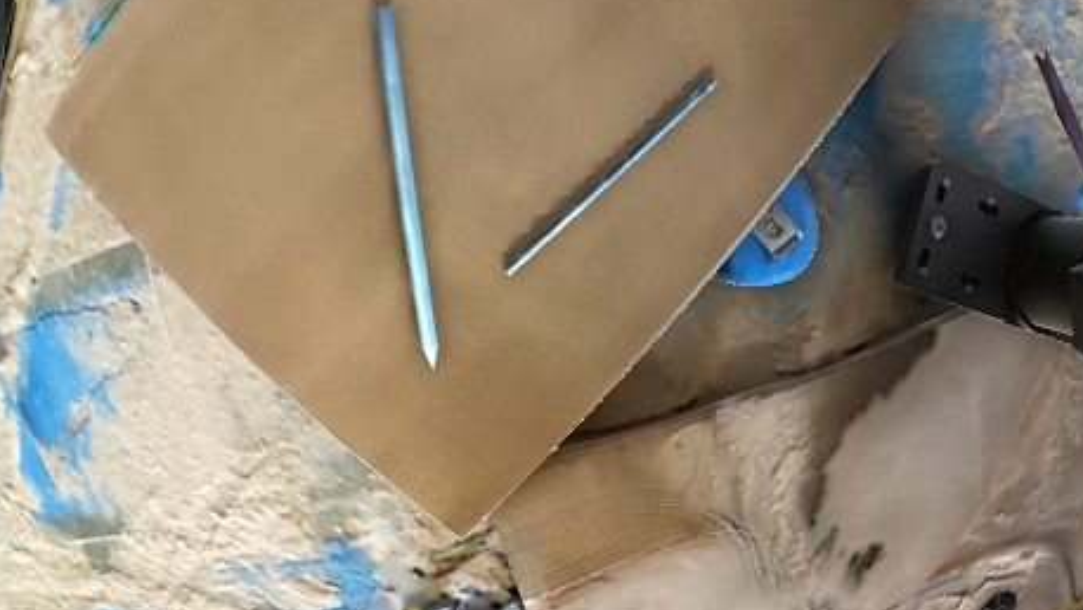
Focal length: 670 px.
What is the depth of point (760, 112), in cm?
27.1
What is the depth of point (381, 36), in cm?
27.0
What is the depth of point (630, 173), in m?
0.274
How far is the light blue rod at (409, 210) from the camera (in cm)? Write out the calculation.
True size ≈ 15.6 cm
Opposite edges: (381, 4), (432, 370)
Size in the image = √((432 − 381)² + (370 − 4)²) = 370 px
Depth = focal length × true size / size in the image = 670 × 15.6 / 370 = 28.2 cm
